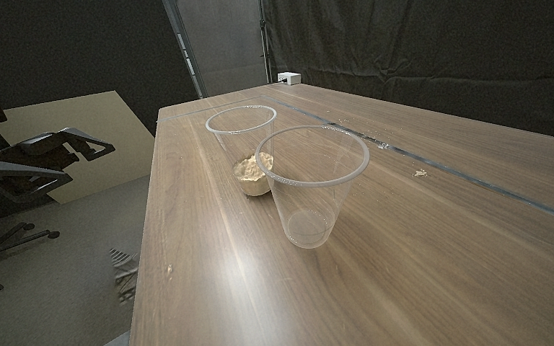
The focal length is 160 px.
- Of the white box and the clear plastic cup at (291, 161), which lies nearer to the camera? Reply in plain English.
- The closer one is the clear plastic cup.
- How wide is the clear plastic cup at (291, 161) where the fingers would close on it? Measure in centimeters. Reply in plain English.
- Maybe 8.6 cm.
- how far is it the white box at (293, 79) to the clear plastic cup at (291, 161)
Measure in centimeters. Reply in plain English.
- Estimated: 84.7 cm.
